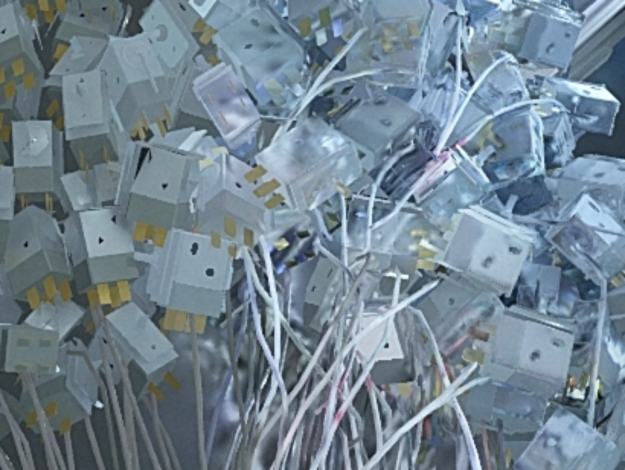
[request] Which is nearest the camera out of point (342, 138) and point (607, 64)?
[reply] point (342, 138)
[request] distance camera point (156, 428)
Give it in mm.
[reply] 957 mm
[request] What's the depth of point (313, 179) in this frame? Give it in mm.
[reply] 957 mm
